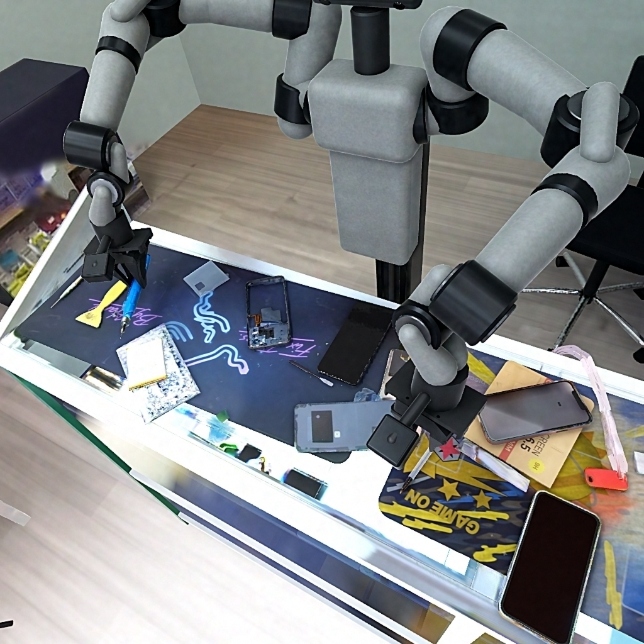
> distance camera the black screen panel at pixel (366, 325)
82.1 cm, roughly.
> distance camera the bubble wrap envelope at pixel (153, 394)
78.6 cm, roughly.
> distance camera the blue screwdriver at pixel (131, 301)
84.4 cm, roughly.
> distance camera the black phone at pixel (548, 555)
57.4 cm, roughly.
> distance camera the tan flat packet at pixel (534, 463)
64.9 cm, roughly.
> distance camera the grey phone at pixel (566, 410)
67.9 cm, roughly.
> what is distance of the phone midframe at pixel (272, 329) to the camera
Looks like 84.7 cm.
